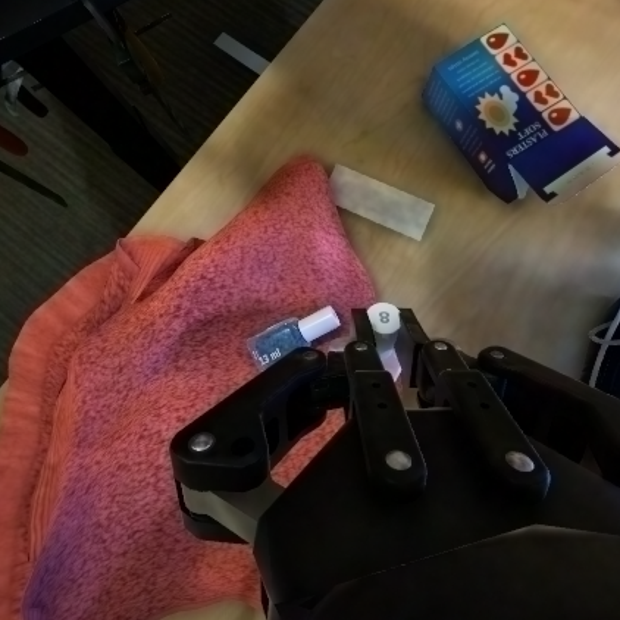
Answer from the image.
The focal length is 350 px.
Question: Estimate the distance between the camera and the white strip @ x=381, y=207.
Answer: 301 millimeters.

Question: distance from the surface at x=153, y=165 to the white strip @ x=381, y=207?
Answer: 551 millimeters.

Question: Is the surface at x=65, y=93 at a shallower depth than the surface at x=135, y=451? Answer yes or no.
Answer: No.

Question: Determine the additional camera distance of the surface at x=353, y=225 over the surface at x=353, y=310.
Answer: 138 millimeters.

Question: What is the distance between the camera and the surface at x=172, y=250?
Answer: 294 millimeters.

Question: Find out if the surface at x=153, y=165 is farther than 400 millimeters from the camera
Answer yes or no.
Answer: Yes.

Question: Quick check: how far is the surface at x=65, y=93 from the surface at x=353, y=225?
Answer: 464 millimeters.

